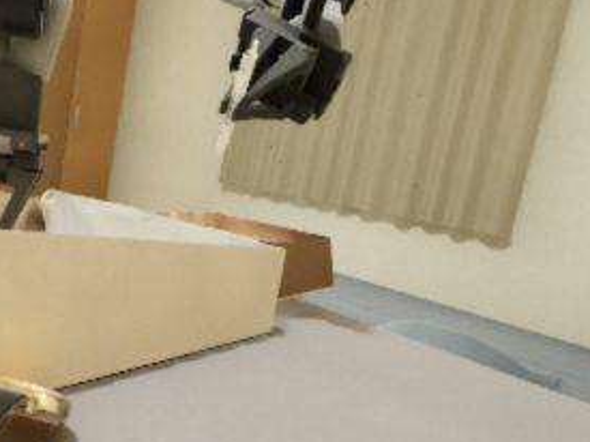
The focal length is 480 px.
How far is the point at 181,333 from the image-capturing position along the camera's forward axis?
1.023ft

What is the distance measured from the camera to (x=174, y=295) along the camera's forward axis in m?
0.30

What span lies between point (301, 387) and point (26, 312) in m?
0.19

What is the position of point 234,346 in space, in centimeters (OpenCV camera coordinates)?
(-5.0, 9.5, 36.6)

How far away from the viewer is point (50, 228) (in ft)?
1.75

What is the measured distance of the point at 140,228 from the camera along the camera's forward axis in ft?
1.55

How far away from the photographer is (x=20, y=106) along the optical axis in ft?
1.04

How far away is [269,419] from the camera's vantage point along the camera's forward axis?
0.890ft

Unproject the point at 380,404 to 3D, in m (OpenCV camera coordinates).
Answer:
(0.046, 0.116, 0.336)

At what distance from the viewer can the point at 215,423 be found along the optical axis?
0.25 meters

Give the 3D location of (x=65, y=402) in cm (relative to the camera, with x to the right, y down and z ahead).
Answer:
(-9.5, 7.6, 18.0)

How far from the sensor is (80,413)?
217 mm

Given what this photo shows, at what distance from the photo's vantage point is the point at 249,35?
1.383 feet
